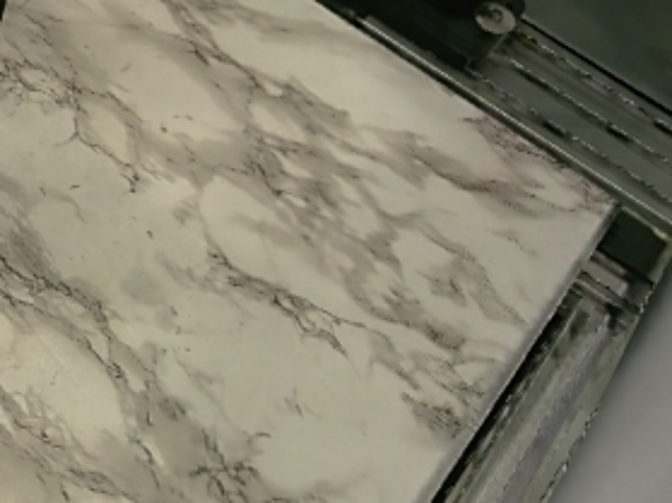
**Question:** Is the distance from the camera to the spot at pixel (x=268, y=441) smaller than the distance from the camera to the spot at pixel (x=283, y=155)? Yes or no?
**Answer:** Yes.

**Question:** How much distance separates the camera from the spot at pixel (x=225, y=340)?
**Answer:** 772mm.

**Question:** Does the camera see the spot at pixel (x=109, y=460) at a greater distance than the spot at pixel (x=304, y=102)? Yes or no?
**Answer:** No.

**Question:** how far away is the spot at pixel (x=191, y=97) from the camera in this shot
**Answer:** 865mm.

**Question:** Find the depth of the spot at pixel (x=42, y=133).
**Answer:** 818mm.

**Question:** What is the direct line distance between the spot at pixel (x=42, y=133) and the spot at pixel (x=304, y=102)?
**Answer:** 178mm.

